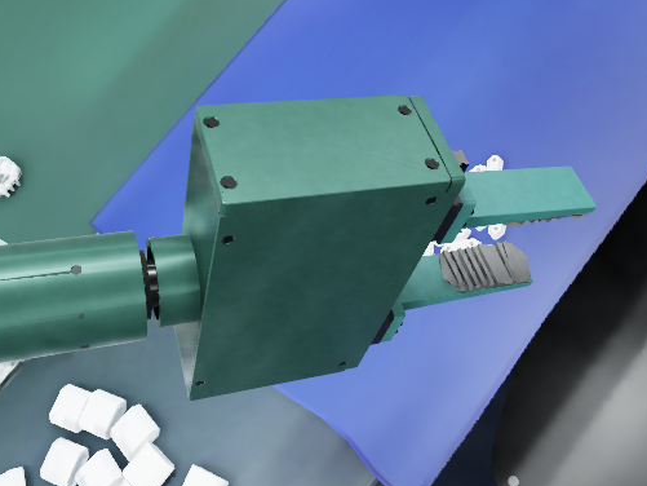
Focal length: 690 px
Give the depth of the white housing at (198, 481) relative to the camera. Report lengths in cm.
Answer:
about 53.7 cm
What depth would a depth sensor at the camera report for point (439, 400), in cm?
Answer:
about 51.6 cm
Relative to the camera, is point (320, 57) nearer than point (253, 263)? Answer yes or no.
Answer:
no
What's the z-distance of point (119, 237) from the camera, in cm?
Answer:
about 26.0 cm
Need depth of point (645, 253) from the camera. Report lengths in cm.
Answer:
about 87.8 cm
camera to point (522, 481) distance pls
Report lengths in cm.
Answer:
about 81.1 cm
